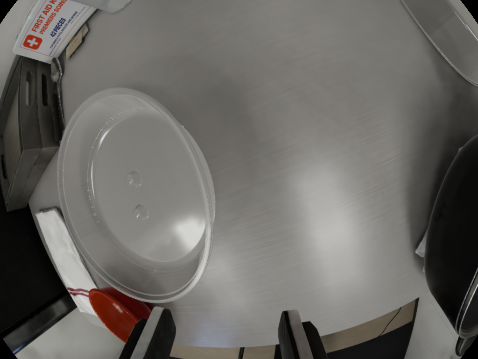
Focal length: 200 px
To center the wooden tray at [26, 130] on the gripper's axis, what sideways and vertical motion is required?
39.4 centimetres left, 12.6 centimetres up
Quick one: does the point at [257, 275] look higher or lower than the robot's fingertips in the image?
Higher
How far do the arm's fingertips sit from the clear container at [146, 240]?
21.5 centimetres
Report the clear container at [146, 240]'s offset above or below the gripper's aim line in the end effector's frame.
5.8 centimetres down
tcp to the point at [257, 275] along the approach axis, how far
13.1 centimetres
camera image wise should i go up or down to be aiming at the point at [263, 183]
Up
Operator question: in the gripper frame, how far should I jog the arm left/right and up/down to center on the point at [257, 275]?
3.0 centimetres right, 8.4 centimetres down
